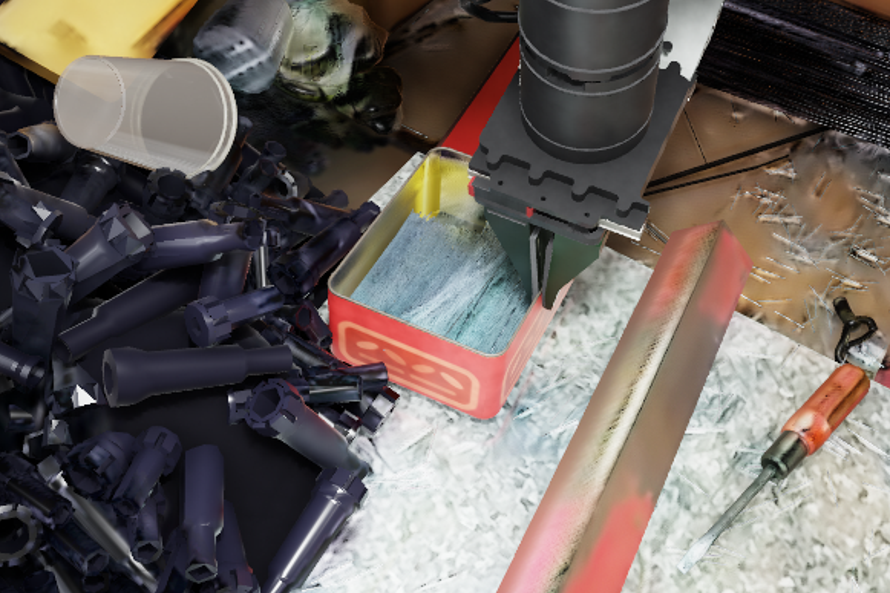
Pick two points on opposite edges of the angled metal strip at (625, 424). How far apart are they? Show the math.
Physical size ≈ 5.0 cm
Opposite edges: (587, 406), (677, 450)
Size in the image = √((677 − 587)² + (450 − 406)²) = 100 px
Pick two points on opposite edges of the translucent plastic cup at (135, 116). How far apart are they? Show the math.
Physical size ≈ 9.0 cm
Opposite edges: (53, 113), (237, 120)
Size in the image = √((237 − 53)² + (120 − 113)²) = 184 px
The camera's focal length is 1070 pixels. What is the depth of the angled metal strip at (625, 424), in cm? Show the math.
Depth = focal length × physical size / size in the image = 1070 × 5.0 / 100 = 53.5 cm
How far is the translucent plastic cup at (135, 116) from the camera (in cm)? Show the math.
Depth = focal length × physical size / size in the image = 1070 × 9.0 / 184 = 52.3 cm
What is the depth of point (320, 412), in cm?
51.1
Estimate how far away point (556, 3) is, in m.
0.377
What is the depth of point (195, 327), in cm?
44.3
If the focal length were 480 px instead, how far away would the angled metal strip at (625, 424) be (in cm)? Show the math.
Depth = focal length × physical size / size in the image = 480 × 5.0 / 100 = 24.0 cm
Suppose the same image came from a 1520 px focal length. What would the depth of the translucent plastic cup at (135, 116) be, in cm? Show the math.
Depth = focal length × physical size / size in the image = 1520 × 9.0 / 184 = 74.3 cm
